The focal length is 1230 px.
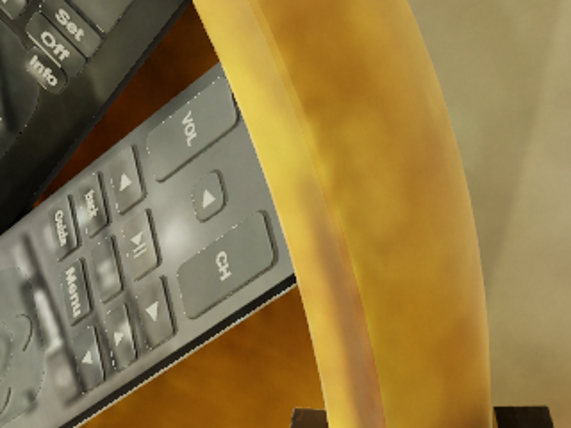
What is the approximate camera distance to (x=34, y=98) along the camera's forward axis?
0.24 m

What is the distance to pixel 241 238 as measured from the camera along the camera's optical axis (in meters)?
0.21

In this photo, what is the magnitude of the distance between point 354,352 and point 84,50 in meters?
0.13

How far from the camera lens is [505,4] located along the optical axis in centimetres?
34.6

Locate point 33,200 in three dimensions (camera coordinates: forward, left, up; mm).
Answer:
(251, 50, 3)

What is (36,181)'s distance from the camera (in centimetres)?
24.7

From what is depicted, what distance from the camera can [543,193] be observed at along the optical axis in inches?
13.86

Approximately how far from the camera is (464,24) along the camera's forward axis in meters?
0.35

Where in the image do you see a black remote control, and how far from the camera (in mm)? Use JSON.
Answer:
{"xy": [22, 362], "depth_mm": 243}

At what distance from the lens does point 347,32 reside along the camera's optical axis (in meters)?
0.13

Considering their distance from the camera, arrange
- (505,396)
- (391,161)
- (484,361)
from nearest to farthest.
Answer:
(391,161) < (484,361) < (505,396)

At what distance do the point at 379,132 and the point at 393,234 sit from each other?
0.036 feet

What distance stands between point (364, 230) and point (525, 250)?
0.816 feet

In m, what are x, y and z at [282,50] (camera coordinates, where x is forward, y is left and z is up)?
(0.115, 0.000, 0.015)

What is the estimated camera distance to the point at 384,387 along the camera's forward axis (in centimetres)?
11.8

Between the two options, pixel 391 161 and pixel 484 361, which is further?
pixel 484 361

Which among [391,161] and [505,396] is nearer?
[391,161]

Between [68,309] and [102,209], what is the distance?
0.02 m
